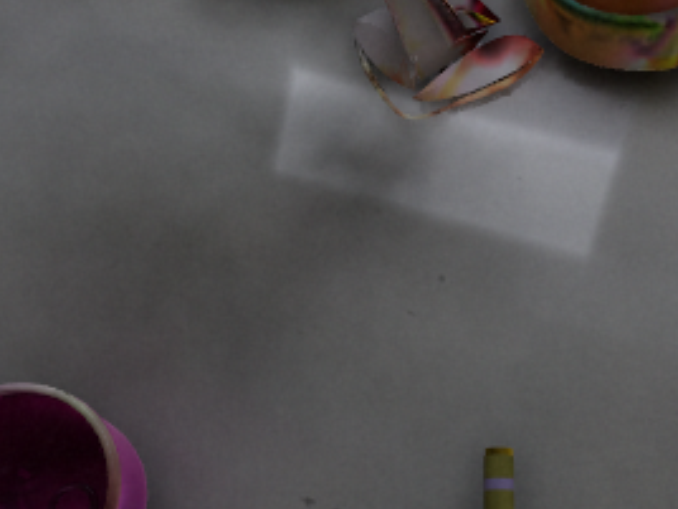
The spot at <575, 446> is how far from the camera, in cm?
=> Roughly 17.5 cm.
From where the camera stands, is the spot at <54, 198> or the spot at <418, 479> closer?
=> The spot at <418, 479> is in front.
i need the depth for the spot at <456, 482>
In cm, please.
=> Roughly 17.7 cm.
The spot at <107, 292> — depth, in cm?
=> The depth is 22.8 cm.
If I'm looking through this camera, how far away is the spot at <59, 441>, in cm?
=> The depth is 19.9 cm.
